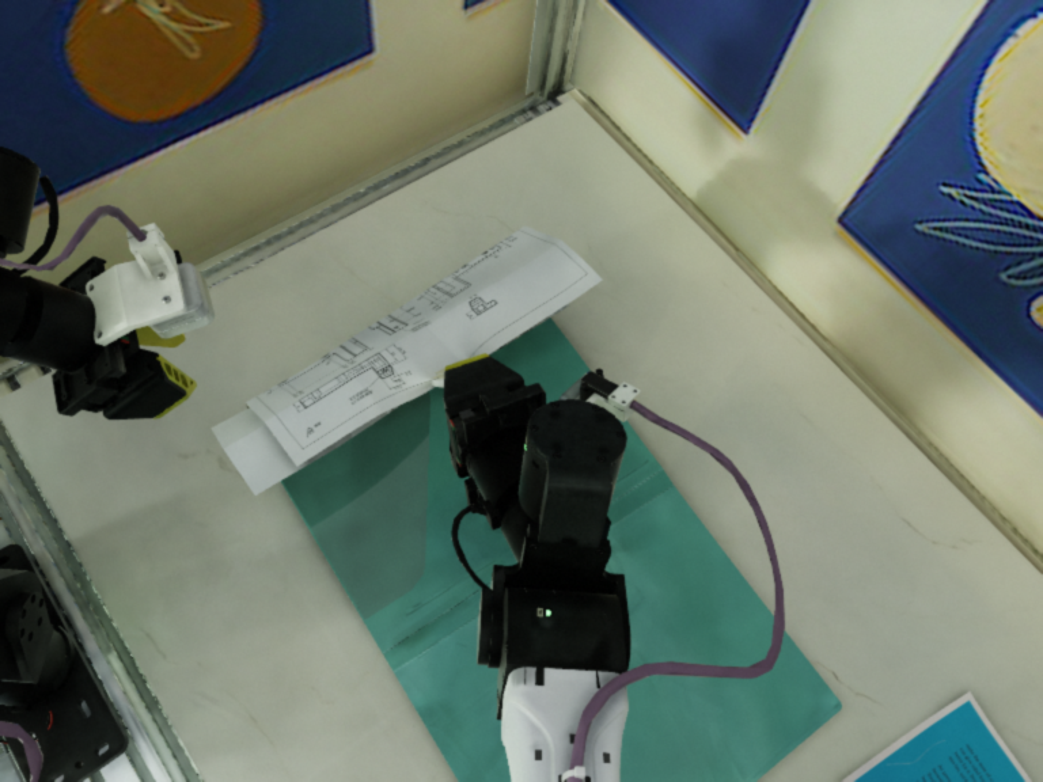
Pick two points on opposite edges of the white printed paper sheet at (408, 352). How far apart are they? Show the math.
True span ≈ 29.6 cm
Edges: (275, 437), (572, 249)
Apparent span = √((572 − 275)² + (437 − 249)²) = 352 px
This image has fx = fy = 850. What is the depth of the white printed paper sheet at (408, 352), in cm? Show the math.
Depth = focal length × true span / apparent span = 850 × 29.6 / 352 = 71.5 cm
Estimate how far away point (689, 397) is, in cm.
86.2
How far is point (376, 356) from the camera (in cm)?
67.5
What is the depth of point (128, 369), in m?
0.62
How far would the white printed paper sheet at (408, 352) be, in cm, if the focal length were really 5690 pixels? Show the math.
Depth = focal length × true span / apparent span = 5690 × 29.6 / 352 = 478.5 cm
